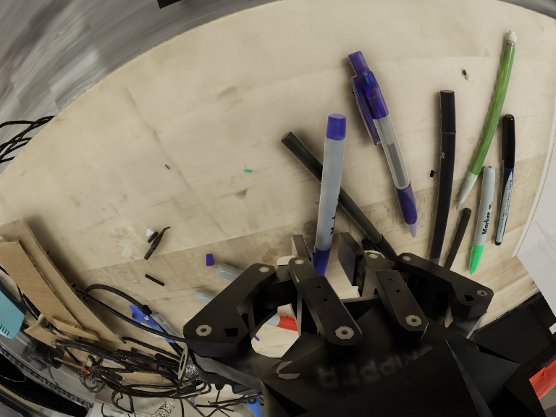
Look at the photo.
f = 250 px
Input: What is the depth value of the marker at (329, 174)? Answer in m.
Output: approx. 0.127 metres
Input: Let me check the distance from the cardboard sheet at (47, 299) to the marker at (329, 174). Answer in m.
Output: approx. 0.323 metres
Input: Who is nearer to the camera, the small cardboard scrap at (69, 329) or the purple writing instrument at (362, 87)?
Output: the purple writing instrument
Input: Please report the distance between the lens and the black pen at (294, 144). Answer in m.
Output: approx. 0.129 metres
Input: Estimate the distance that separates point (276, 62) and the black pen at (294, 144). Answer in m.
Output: approx. 0.046 metres
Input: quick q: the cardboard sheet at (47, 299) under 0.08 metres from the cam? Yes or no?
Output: no
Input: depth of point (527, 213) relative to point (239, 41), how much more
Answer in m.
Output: approx. 0.072 metres
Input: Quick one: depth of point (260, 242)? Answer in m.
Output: approx. 0.178 metres
